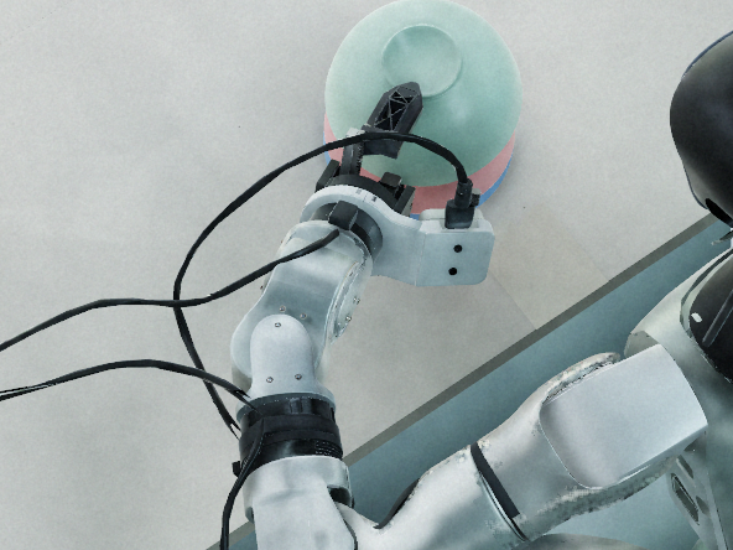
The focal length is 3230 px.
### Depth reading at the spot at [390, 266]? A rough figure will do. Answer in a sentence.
It's about 2.1 m away.

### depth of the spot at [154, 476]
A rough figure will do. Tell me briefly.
Depth: 2.2 m.

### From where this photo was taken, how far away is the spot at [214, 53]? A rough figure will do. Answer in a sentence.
The camera is 2.3 m from the spot at [214, 53].

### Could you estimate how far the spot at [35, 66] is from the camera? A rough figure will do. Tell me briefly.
Maybe 2.3 m.

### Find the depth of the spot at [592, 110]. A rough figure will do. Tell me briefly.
2.3 m from the camera.

